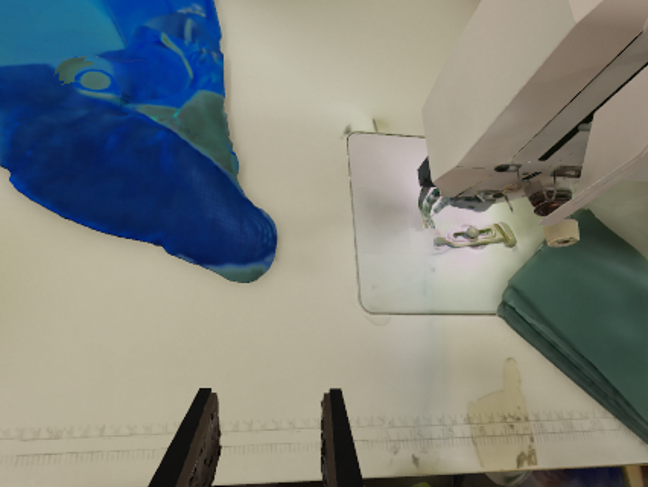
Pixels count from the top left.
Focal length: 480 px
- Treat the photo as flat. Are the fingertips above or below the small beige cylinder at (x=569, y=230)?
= Below.
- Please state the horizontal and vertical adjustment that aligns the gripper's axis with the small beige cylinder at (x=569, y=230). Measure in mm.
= 175 to the right and 36 up
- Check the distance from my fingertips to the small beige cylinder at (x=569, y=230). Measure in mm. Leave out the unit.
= 230
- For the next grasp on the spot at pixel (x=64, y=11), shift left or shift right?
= left
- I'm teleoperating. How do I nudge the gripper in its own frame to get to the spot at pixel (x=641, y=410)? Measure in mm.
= 281 to the right, 124 down and 197 forward
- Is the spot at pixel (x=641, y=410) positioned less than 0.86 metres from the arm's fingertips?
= Yes.
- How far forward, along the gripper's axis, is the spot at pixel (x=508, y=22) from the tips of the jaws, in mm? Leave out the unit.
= 114
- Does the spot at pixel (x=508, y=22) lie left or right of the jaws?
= right
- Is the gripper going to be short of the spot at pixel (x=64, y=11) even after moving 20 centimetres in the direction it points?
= Yes.
